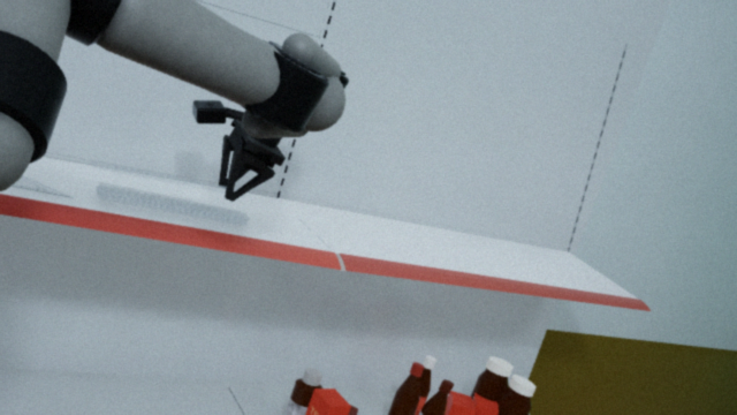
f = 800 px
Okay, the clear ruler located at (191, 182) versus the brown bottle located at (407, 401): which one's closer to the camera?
The clear ruler is in front.
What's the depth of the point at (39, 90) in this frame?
Looks like 58.6 cm.
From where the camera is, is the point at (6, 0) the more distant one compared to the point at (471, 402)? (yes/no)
No
